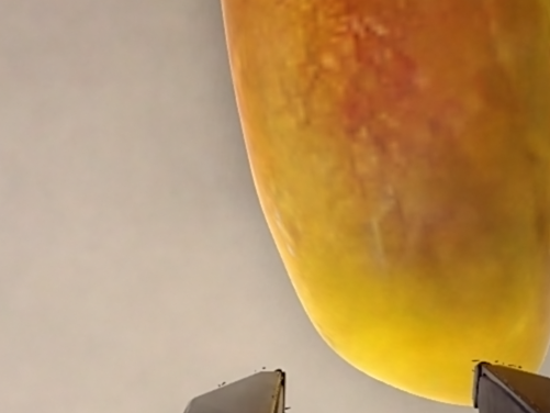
How far to the left or right of where the gripper is pointing is the spot at (131, 255) in cm? Digits only. Positive means right.
-4.2
With 3 centimeters more along my pointing direction, would I still be short of the spot at (131, 255)?
Yep
Quick one: fingertip distance to the spot at (41, 278) in cm? Digits only.
9.1
